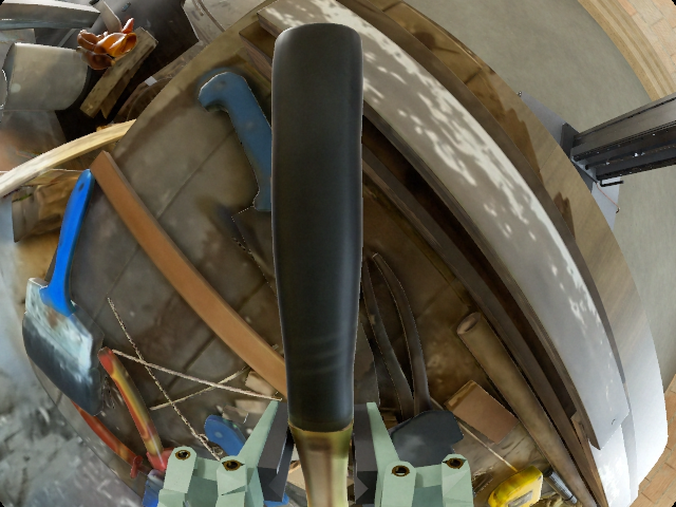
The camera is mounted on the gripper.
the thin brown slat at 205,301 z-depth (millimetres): 184
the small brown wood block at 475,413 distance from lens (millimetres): 186
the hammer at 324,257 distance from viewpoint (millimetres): 90
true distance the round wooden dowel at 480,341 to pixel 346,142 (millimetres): 165
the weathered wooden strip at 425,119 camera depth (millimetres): 126
